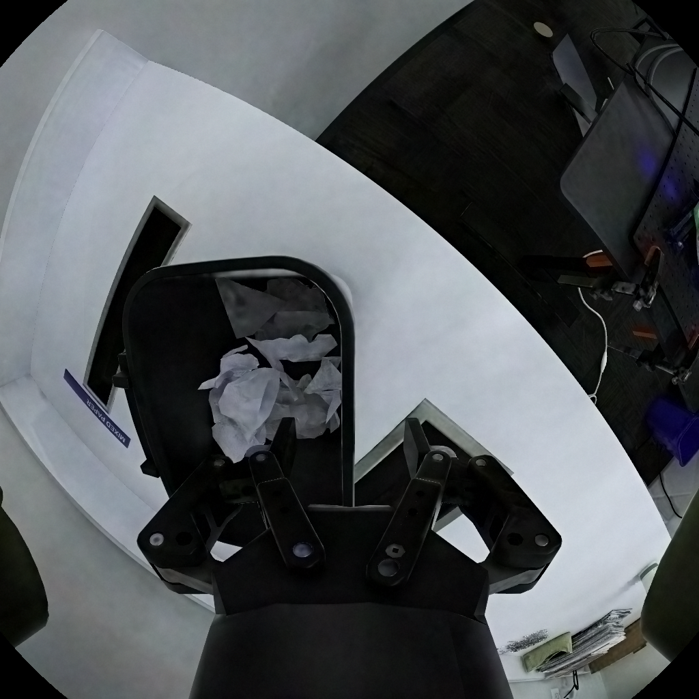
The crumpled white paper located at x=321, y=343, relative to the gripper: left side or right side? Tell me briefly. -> left
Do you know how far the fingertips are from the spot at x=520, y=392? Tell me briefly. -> About 223 mm from the spot at x=520, y=392.
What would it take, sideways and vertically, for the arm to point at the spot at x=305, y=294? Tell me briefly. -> About 35 mm left and 66 mm up.
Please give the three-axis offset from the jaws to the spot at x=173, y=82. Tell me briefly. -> I'd say 215 mm left, 338 mm up and 159 mm forward.
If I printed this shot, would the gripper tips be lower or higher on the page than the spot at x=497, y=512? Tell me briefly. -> The gripper tips are higher in the shot.
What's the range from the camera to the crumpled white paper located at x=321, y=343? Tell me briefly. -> It's about 225 mm away.
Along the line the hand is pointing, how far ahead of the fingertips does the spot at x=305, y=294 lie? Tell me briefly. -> Approx. 87 mm.
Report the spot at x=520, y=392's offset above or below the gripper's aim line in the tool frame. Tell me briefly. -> Move 37 mm down.
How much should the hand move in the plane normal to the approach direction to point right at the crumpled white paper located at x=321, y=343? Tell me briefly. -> Go 20 mm left and 33 mm up.
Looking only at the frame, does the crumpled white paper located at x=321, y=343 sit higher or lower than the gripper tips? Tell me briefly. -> The crumpled white paper located at x=321, y=343 is higher in the frame.
